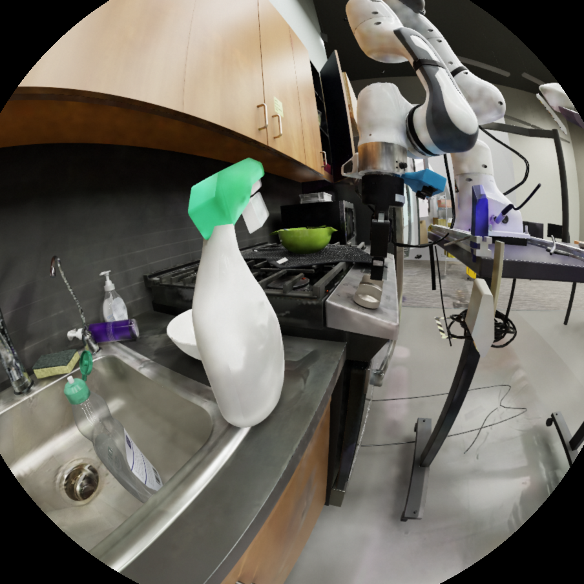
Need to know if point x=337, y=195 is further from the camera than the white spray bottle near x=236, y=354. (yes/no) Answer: Yes.
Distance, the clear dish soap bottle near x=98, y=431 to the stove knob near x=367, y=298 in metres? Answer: About 0.434 metres.
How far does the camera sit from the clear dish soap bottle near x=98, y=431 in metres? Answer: About 0.149 metres.
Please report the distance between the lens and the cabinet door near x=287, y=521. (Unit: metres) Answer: About 0.276 metres.
